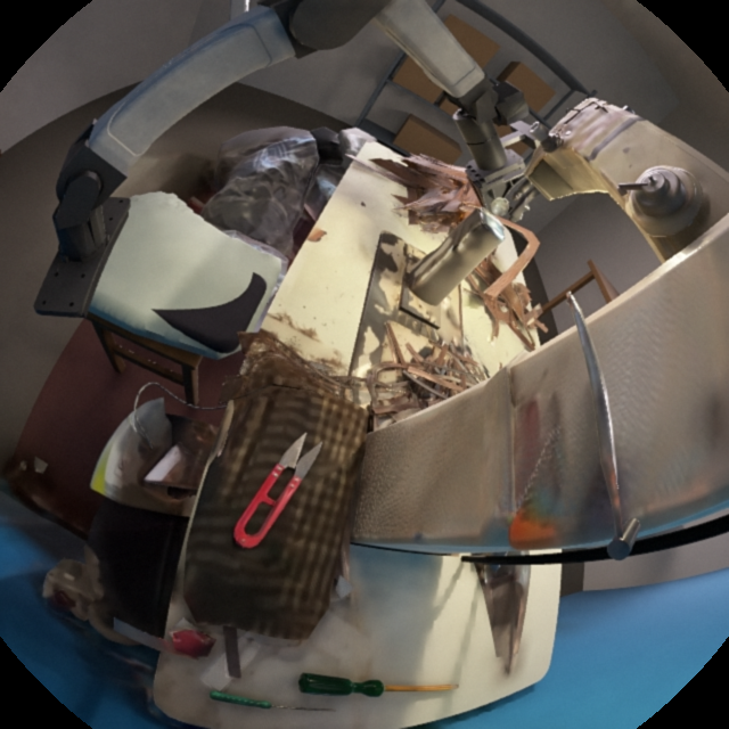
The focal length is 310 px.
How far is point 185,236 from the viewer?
606 mm

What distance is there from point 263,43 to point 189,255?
1.792 feet

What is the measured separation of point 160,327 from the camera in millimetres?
555

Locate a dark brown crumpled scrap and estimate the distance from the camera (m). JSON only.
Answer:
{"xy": [260, 376], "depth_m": 0.307}

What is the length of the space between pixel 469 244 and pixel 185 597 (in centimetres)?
51.0

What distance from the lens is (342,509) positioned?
28.0cm

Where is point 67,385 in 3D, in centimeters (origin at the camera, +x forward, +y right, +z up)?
(71.1, -99.1, -7.0)

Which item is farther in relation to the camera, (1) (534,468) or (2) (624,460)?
(1) (534,468)

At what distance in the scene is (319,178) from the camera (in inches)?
49.29

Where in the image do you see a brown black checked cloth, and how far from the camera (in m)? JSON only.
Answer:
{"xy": [289, 562], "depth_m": 0.230}

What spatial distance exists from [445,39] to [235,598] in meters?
0.58

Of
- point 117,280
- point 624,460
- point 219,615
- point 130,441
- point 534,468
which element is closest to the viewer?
point 624,460

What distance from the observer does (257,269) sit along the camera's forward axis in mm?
722

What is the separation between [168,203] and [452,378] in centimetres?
76.9

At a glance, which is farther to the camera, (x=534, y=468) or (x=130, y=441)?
(x=130, y=441)

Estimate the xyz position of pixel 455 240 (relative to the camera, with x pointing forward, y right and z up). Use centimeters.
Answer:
(41.1, 12.9, 17.7)

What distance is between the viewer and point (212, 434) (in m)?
0.40

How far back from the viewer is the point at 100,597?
0.21 meters

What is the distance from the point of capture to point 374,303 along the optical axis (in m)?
0.45

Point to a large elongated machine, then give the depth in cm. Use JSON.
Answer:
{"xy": [509, 442], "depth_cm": 16.6}
